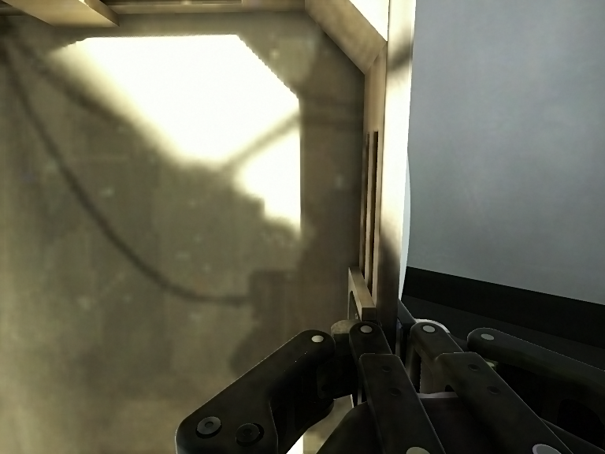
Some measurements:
The spot at pixel <521, 135> lies at roughly 80.6 centimetres from the camera.
Comparing how far the spot at pixel <163, 440> and the spot at pixel <380, 404> are from the camera, the nearer is the spot at pixel <380, 404>.
The spot at pixel <176, 226> is at a depth of 17.6 centimetres.
